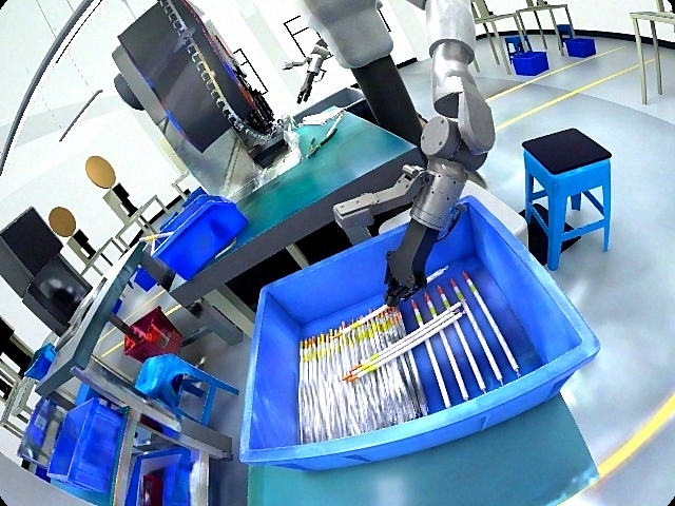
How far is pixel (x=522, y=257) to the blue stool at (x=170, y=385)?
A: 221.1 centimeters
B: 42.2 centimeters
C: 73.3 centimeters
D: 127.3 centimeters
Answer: D
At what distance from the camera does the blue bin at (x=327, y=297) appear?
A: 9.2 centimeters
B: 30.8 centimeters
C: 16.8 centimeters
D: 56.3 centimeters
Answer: D
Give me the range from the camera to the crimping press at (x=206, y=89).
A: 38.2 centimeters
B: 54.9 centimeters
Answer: A
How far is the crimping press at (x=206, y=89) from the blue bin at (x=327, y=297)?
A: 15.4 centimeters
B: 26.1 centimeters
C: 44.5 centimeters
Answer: C
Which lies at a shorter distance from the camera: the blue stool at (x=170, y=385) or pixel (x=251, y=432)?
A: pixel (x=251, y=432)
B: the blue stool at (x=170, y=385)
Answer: A
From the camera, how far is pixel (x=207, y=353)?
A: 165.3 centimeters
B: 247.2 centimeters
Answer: A
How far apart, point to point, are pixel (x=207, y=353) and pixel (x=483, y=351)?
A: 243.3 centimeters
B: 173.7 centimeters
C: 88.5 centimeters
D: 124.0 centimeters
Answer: B
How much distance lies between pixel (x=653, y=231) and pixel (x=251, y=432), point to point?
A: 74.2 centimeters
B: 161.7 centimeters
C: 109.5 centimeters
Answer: B
